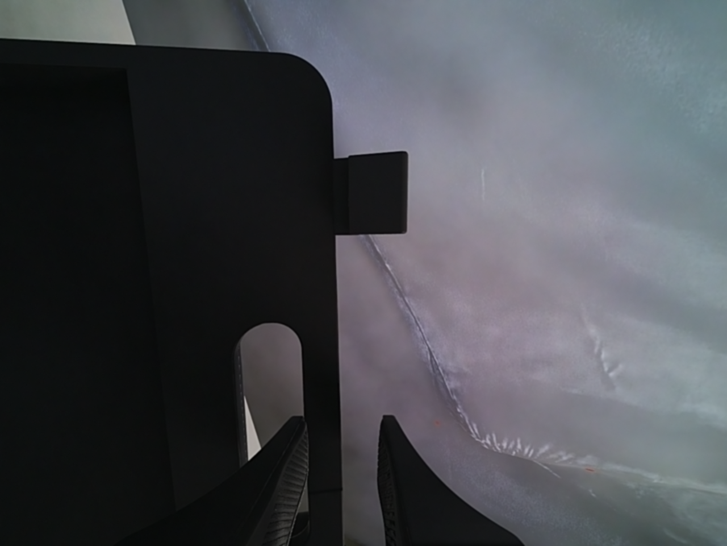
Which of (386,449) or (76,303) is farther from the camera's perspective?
(76,303)

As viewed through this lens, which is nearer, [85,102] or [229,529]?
[229,529]

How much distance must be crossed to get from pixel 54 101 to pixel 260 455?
5.49 inches

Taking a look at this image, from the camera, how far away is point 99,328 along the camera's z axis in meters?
0.128

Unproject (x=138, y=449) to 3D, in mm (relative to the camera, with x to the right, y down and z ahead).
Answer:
(-95, 74, 137)

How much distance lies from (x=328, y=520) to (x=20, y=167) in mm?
174

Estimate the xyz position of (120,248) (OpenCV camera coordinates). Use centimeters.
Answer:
(-9.3, -0.9, 12.5)

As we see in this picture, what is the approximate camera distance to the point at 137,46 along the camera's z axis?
3.84 inches

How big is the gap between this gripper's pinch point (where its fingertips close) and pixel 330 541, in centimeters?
4.4

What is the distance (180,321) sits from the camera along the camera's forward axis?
110 mm

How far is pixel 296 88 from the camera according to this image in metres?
0.105

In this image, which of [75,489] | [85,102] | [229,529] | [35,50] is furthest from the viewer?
[75,489]

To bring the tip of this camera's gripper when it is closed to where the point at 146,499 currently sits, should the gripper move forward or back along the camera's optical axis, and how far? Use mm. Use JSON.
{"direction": "forward", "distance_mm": 18}

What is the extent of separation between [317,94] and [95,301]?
11.5 cm

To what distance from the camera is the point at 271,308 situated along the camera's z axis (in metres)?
0.114

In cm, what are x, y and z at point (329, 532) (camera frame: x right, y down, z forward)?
(-1.4, 10.3, 12.9)

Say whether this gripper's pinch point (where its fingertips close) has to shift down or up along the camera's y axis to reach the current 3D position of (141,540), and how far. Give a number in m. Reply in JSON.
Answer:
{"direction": "up", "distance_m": 0.017}

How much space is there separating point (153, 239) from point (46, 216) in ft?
0.170

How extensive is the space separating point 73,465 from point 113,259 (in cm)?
8.9

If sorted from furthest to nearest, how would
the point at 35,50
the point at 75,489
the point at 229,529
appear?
the point at 75,489
the point at 35,50
the point at 229,529

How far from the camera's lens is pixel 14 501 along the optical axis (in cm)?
13.3

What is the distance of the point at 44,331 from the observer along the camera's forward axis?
0.125m

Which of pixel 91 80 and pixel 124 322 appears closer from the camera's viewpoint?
pixel 91 80

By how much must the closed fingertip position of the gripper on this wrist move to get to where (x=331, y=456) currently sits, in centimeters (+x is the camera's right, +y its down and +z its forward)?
(-0.5, 0.7, 0.3)

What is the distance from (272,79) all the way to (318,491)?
0.149 metres

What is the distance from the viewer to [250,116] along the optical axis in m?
0.104

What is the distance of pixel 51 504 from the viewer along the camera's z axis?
0.135 meters
